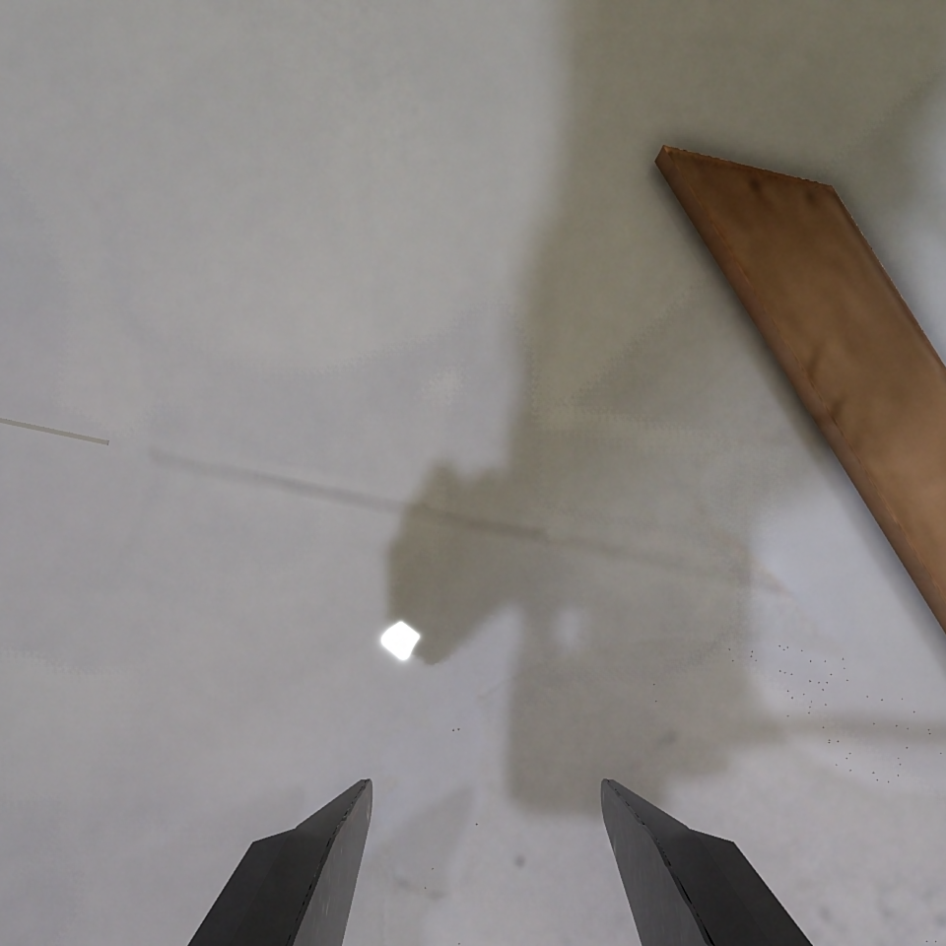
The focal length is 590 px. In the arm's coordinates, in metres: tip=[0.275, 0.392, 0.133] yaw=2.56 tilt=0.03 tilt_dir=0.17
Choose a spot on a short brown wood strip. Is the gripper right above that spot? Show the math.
Short brown wood strip: pixel (910, 438)
Where the gripper would land: (485, 701)
Error right in the picture ≈ 0.116 m
Error up in the picture ≈ 0.075 m
Picture right, in the arm's axes = (cos(yaw), sin(yaw)) = (cos(2.56), sin(2.56)) = (-0.836, 0.549)
Picture up, in the arm's axes = (-sin(yaw), cos(yaw)) = (-0.549, -0.836)
Move = error right * picture right + error up * picture up = 0.116 * (-0.836, 0.549) + 0.075 * (-0.549, -0.836) = (-0.138, 0.001) m
New position = tip + move = (0.275, 0.392) + (-0.138, 0.001) = (0.137, 0.393) m
Length of the move = sqrt((-0.138)^2 + 0.001^2) = 0.138 m
Lined up (within 0.02 m)? 0.138 >= 0.02, so no
